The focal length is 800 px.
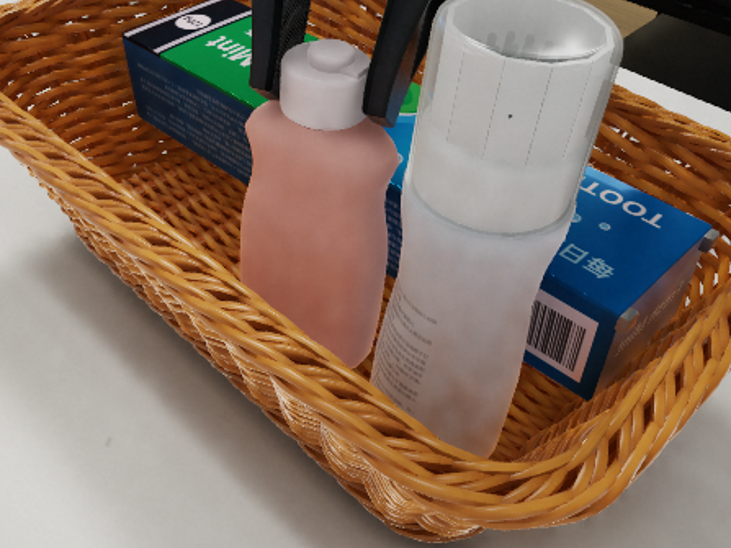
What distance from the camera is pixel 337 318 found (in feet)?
0.853

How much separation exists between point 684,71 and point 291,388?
966 mm

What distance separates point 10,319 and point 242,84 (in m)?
0.132

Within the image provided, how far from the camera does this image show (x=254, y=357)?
19.7 centimetres

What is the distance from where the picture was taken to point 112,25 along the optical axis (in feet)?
1.157

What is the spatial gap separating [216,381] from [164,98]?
0.126 m

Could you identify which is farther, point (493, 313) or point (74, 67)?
point (74, 67)

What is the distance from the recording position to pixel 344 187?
22.8 cm

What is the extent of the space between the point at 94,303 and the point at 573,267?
0.194 m

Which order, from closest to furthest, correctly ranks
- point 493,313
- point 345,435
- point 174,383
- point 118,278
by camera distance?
1. point 345,435
2. point 493,313
3. point 174,383
4. point 118,278

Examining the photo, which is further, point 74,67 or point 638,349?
point 74,67

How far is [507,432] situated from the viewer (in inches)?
10.95

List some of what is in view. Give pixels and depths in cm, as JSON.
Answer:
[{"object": "white bottle", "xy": [483, 305], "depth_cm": 20.8}]

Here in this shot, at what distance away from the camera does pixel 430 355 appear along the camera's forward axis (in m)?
0.223

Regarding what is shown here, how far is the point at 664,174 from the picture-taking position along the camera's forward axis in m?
0.299

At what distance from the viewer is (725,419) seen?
1.023 ft

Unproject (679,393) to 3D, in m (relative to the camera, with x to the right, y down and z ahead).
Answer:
(0.076, 0.029, 0.198)

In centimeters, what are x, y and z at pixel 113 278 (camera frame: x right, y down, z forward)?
(-10.8, 0.2, 33.7)
